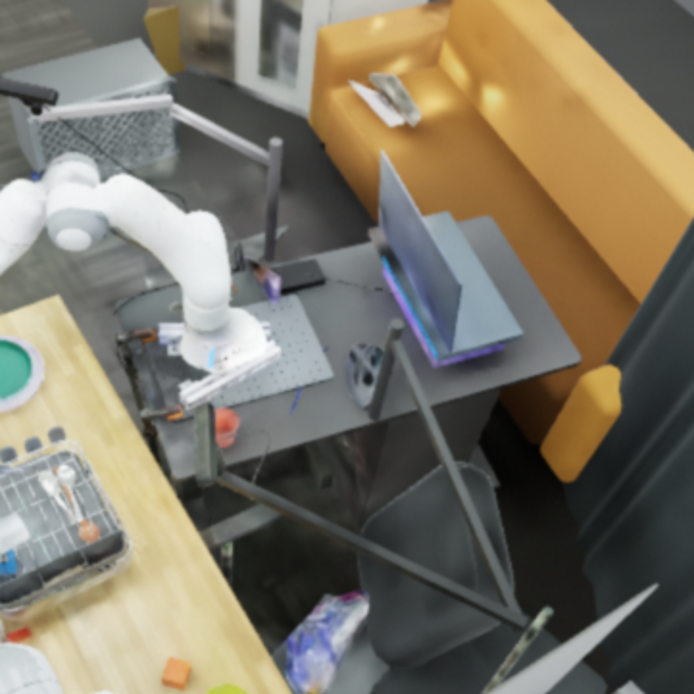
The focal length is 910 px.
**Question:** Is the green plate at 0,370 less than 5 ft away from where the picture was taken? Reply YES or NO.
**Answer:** NO

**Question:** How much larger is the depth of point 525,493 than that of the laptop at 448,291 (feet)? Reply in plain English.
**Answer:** Depth-wise, point 525,493 exceeds the laptop at 448,291 by 3.0 ft.

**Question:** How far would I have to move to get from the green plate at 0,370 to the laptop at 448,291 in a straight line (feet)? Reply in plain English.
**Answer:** The green plate at 0,370 and the laptop at 448,291 sit about 3.9 ft from each other.

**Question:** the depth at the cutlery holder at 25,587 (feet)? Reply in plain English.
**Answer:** In this image, the depth of the cutlery holder at 25,587 is roughly 6.4 ft.

